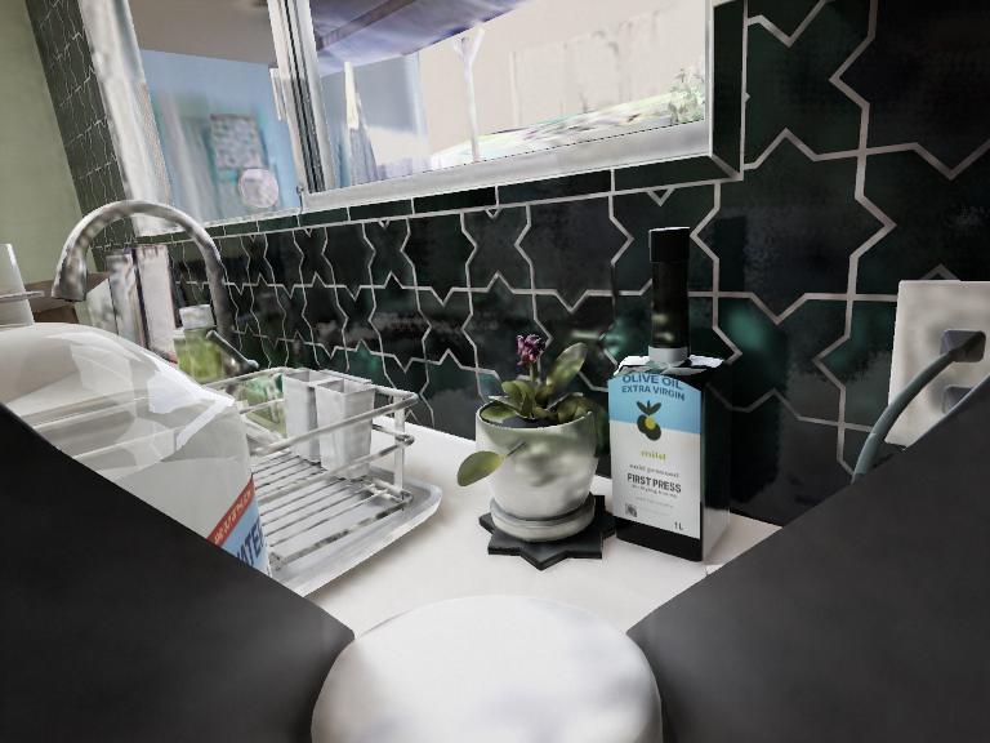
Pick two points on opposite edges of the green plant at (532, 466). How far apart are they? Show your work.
Physical size ≈ 17.5 cm
Opposite edges: (514, 537), (562, 352)
Apparent size = √((562 − 514)² + (537 − 352)²) = 191 px
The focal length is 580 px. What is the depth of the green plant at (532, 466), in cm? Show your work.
Depth = focal length × physical size / apparent size = 580 × 17.5 / 191 = 53.1 cm
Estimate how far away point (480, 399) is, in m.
0.78
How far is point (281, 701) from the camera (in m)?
0.06
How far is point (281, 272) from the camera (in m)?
1.07
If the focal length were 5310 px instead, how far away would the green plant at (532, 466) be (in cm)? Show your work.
Depth = focal length × physical size / apparent size = 5310 × 17.5 / 191 = 486.5 cm
